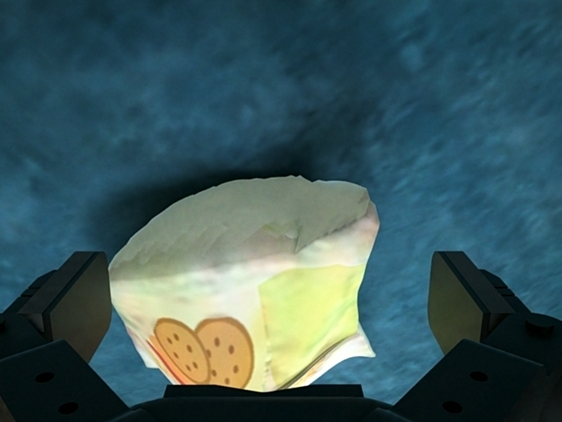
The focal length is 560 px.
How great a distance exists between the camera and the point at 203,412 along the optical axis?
81mm

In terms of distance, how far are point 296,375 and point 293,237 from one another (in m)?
0.064

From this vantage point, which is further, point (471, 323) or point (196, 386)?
point (471, 323)

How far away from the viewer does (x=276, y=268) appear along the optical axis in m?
0.157

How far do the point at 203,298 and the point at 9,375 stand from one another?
8.6 cm

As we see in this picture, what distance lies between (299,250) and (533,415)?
7.9 centimetres

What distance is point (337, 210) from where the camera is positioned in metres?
0.146

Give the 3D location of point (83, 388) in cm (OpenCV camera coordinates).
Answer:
(-2.7, 2.4, 7.6)

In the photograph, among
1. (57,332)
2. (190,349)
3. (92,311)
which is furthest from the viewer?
(190,349)

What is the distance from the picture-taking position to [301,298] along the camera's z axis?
16.4cm

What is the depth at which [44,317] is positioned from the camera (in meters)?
0.110

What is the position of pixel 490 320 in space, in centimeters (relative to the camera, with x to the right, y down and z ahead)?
(4.2, 2.2, 11.1)

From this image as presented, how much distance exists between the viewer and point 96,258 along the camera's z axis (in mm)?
138

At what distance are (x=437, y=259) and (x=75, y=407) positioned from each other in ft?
0.316

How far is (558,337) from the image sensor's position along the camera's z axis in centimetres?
9.9

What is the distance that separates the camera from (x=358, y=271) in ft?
0.524

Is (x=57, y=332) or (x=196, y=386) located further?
(x=57, y=332)
